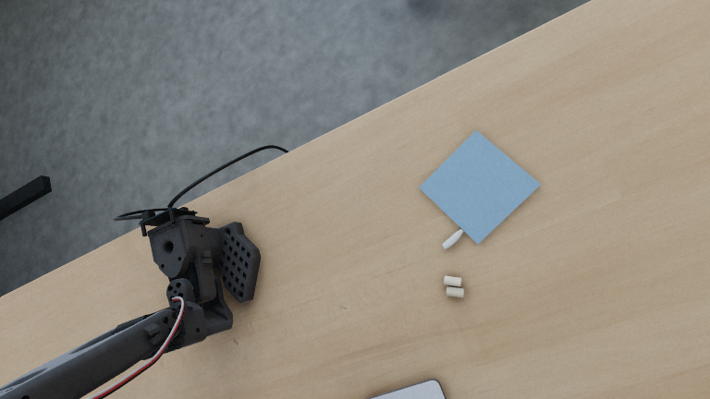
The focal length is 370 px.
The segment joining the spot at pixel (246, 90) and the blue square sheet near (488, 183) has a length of 1.22 m.
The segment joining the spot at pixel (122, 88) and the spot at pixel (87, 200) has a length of 0.50 m.
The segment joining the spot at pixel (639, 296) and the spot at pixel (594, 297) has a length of 0.03 m.
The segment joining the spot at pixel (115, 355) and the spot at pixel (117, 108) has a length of 1.64 m.
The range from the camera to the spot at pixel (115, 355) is 0.24 m.
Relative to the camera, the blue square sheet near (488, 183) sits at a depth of 0.34 m.
